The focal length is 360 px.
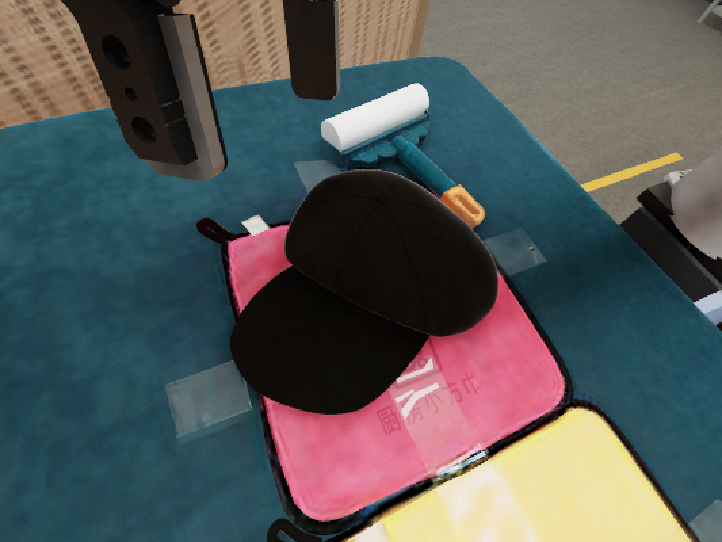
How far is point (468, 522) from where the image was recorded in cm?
28.2

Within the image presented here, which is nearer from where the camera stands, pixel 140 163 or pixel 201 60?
pixel 201 60

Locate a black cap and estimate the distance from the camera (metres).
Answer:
(343, 351), 0.322 metres

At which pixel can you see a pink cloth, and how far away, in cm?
(451, 397), 32.9 cm

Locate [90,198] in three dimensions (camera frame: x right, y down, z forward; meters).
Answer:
(-0.292, -0.078, 0.400)

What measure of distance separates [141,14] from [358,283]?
25.6 cm

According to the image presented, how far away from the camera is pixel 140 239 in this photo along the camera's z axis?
0.38 metres

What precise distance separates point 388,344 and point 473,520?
15.4 cm

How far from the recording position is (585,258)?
433 millimetres

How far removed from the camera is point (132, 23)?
0.238 ft

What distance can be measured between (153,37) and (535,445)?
1.223 ft

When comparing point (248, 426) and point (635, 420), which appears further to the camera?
point (635, 420)

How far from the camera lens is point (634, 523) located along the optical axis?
292 mm

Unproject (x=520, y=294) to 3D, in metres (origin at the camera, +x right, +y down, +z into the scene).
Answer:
(0.179, 0.026, 0.393)

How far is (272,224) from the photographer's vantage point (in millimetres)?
404

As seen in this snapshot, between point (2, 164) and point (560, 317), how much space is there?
63.7 cm

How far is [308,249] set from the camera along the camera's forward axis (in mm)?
313

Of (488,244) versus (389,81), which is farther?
(389,81)

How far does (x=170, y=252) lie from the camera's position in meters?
0.38
